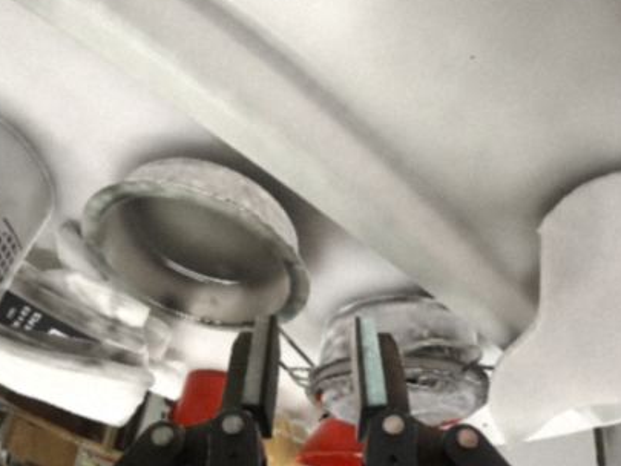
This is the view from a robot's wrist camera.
[INFO] the small round metal container at (152, 244) distance from viewpoint (millimeters): 185
[INFO] farther from lens, the steel colander at (419, 365) or the point at (331, 293): point at (331, 293)
[INFO] point-to-point distance the steel colander at (419, 365)–the small round metal container at (152, 244) (millimeters): 141
[INFO] d(the point at (331, 293), the point at (341, 68)) (millimeters): 122
[INFO] farther from lens, the point at (341, 68) or the point at (55, 175): point at (55, 175)
[INFO] more remote of the point at (161, 242) and the point at (368, 120): point at (161, 242)
[INFO] the point at (353, 178) depth estimate (millimeters): 105
[INFO] 3D dist the point at (368, 120) to the point at (161, 242) (millimeters): 121
